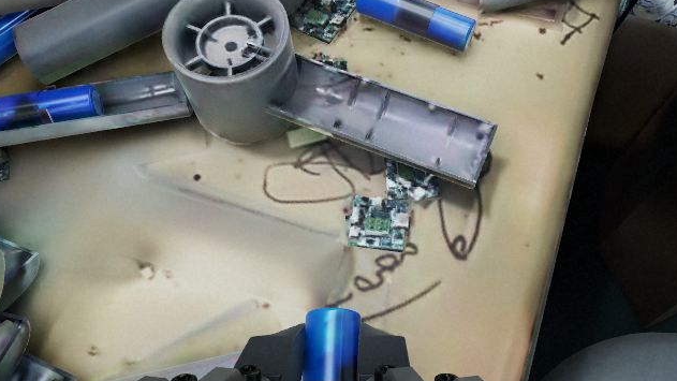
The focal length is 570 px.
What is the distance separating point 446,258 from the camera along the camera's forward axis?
0.258 metres

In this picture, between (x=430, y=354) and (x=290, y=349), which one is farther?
(x=430, y=354)

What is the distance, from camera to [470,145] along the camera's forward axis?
26.1cm

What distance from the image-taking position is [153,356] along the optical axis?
24.7cm

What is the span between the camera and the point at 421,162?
0.258 meters

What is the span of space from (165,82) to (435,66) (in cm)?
14.1

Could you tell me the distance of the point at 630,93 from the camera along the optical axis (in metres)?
0.859

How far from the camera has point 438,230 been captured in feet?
0.865

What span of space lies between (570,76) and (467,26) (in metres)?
0.061

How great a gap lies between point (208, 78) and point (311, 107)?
55 millimetres

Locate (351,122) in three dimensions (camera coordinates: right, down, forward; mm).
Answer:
(6, -32, 271)

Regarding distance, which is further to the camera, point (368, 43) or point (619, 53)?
point (619, 53)

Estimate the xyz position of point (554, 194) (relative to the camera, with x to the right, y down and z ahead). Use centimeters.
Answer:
(10.2, 0.2, 26.8)

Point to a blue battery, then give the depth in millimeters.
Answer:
(424,13), 295 millimeters

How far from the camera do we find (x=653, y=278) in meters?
0.830

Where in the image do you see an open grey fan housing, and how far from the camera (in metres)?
[219,29], 0.267 metres

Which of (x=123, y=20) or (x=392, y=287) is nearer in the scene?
(x=392, y=287)

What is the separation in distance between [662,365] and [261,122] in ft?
1.923

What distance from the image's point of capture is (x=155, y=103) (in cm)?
29.8
